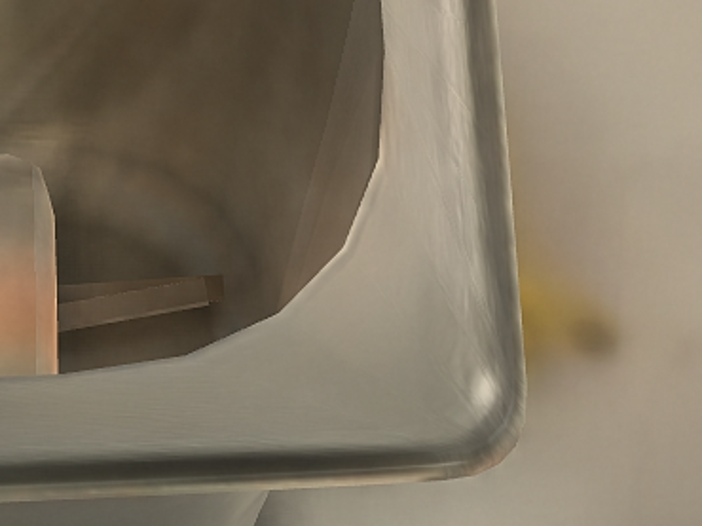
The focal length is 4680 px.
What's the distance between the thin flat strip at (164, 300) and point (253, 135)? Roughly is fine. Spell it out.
Three centimetres.
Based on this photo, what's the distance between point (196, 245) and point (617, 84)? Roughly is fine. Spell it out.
Six centimetres.
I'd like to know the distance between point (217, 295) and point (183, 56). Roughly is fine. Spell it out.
Three centimetres.
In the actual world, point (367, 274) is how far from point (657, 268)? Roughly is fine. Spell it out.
Eleven centimetres.
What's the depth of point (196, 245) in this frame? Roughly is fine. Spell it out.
Fifty-eight centimetres.
